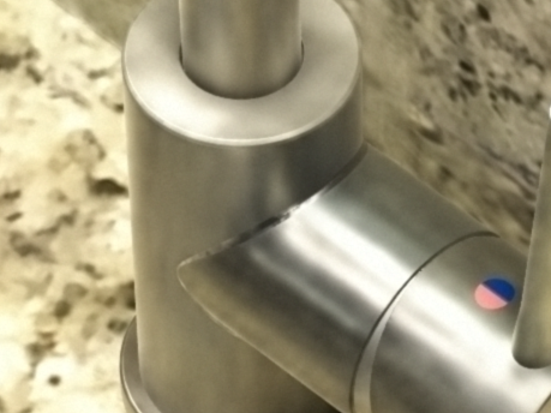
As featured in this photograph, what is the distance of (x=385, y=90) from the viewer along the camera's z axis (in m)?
1.00

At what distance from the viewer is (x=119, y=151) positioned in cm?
105.7

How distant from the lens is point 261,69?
3.022 ft

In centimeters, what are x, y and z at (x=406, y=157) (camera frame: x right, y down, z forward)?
(2.8, -1.1, 101.1)

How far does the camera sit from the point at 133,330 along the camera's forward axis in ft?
3.33

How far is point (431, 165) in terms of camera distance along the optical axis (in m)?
1.00

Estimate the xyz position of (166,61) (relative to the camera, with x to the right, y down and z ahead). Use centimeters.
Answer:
(-2.2, -2.9, 93.3)

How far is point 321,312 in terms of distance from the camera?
0.93 metres

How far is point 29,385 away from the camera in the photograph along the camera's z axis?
1014 mm

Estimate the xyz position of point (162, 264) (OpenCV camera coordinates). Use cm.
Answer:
(-2.3, 1.2, 95.8)

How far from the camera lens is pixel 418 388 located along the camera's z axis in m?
0.92

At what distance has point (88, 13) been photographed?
108.0 centimetres
